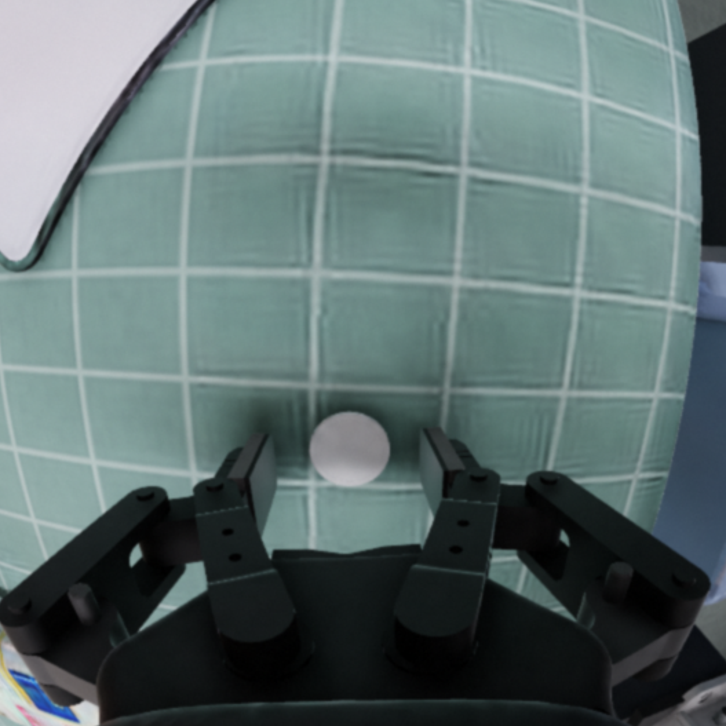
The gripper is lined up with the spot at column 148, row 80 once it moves 7.3 centimeters left and 14.0 centimeters up.
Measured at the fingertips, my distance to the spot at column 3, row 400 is 15.6 centimeters.
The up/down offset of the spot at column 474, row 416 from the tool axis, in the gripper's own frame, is 1.2 centimeters up.
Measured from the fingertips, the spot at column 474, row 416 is 4.9 centimeters away.
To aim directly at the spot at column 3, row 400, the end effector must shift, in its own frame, up.
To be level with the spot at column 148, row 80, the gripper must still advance 0.7 centimeters.
